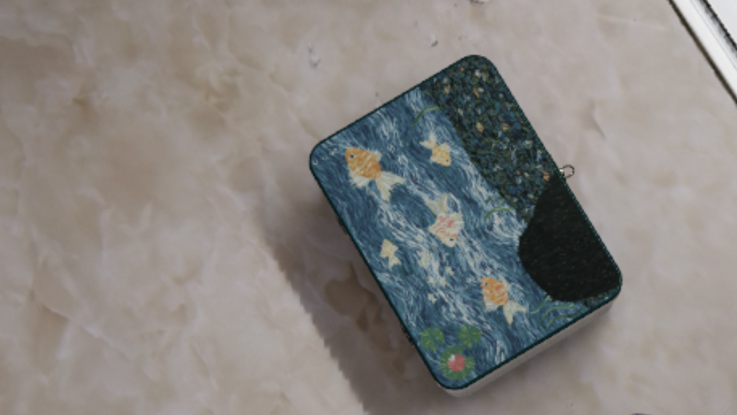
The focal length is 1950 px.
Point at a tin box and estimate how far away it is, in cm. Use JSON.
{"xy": [395, 188], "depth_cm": 117.6}
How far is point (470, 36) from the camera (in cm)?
126.5
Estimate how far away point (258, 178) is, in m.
1.255
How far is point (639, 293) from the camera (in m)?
1.240
